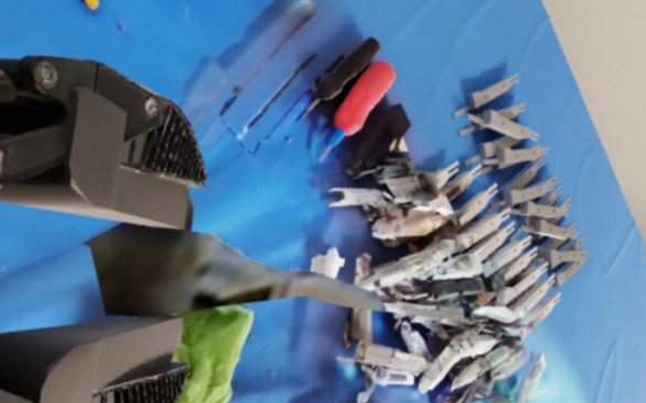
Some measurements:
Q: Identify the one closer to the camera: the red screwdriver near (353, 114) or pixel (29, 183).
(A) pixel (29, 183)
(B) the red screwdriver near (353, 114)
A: (A) pixel (29, 183)
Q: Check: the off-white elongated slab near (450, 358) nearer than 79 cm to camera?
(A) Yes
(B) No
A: (A) Yes
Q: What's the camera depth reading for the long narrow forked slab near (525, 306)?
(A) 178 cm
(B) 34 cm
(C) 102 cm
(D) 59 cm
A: (D) 59 cm
